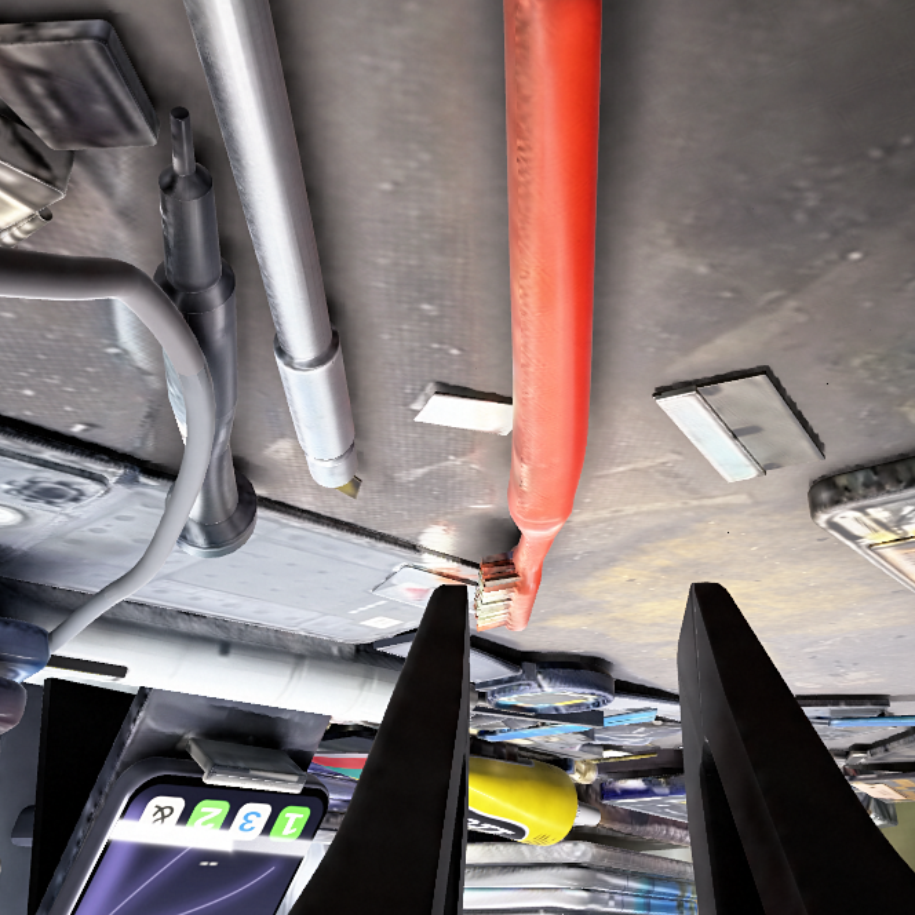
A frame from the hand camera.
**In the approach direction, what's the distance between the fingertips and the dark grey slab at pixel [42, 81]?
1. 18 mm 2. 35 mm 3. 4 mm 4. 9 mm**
2. 35 mm

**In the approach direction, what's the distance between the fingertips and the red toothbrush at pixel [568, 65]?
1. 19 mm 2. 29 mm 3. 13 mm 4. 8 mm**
2. 29 mm

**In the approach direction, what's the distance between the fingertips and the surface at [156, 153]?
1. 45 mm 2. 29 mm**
1. 45 mm

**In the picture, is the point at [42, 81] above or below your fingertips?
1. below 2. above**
2. above

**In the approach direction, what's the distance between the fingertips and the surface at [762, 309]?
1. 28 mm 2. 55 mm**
2. 55 mm

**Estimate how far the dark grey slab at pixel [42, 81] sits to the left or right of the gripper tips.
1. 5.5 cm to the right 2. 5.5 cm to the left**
2. 5.5 cm to the left

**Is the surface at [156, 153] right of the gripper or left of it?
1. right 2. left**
2. left

